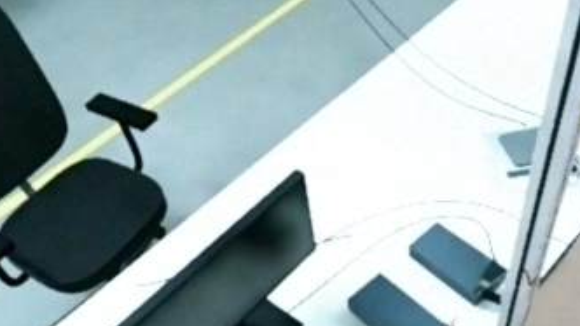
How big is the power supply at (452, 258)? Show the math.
Actual size ~ 19.0 cm
Edge pixels: (421, 234), (494, 291)
Size in the image = sqrt((494 - 421)**2 + (291 - 234)**2) = 93 px
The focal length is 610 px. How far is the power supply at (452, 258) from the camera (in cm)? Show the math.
Distance = focal length * actual size / size in the image = 610 * 19.0 / 93 = 124.6 cm
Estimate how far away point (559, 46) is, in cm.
68.6
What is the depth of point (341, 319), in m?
1.261
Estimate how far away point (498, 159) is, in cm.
143.9
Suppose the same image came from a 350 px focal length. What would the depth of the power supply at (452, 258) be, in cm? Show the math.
Distance = focal length * actual size / size in the image = 350 * 19.0 / 93 = 71.5 cm
